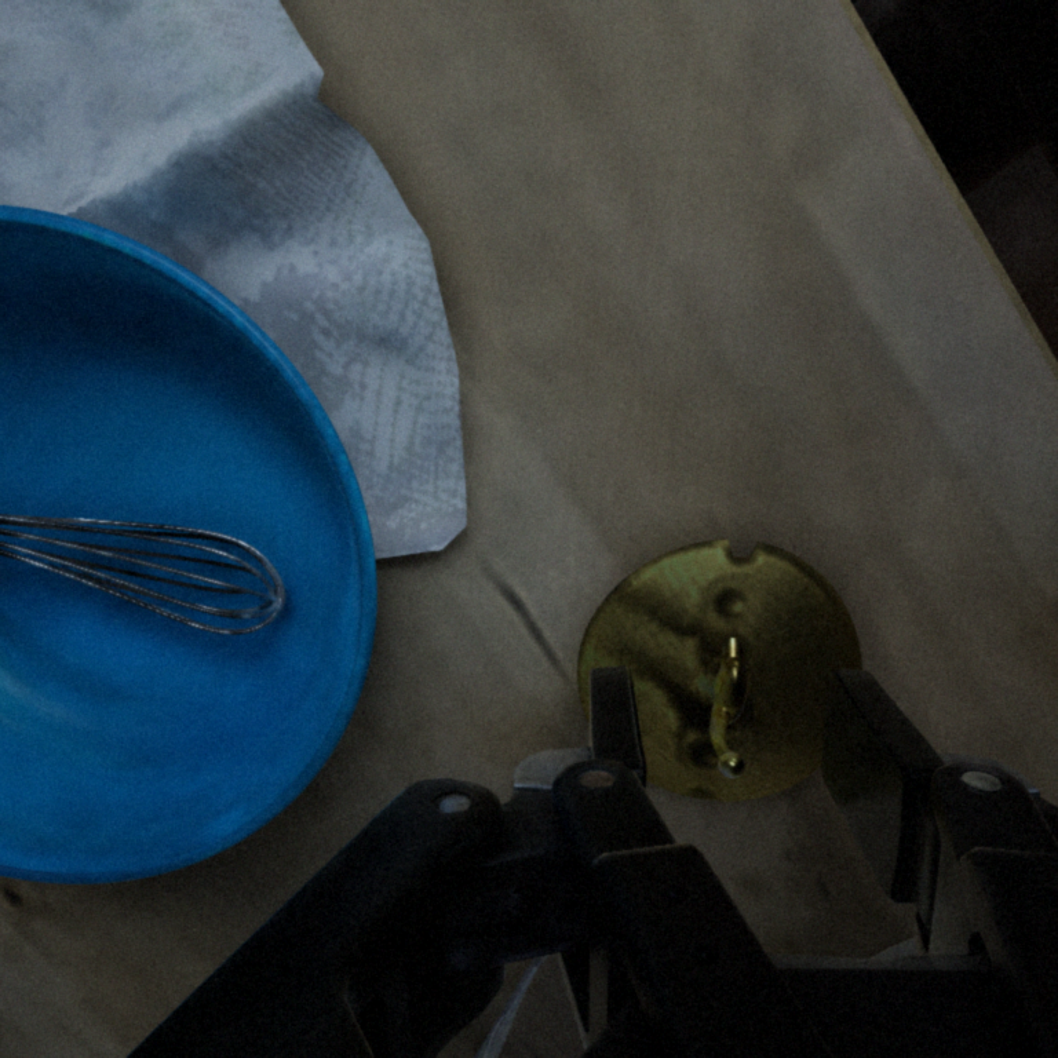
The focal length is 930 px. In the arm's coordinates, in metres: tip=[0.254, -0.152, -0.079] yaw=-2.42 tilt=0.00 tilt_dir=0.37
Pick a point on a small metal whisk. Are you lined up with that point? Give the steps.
Small metal whisk: at (277, 595)
Going straight down, the gripper lands at: (707, 672)
Gap right in the image ~ -0.085 m
Gap up in the image ~ 0.018 m
Image right, in the arm's axes = (cos(yaw), sin(yaw)) = (cos(-2.42), sin(-2.42)) = (-0.751, -0.661)
Image up, in the arm's axes = (-sin(yaw), cos(yaw)) = (0.661, -0.751)
Move = gap right * image right + gap up * image up = -0.085 * (-0.751, -0.661) + 0.018 * (0.661, -0.751) = (0.076, 0.043) m
Target = tip + move = (0.254, -0.152) + (0.076, 0.043) = (0.330, -0.109) m
Length of the move = sqrt(0.076**2 + 0.043**2) = 0.087 m
Lined up (within 0.02 m)? 0.087 >= 0.02, so no
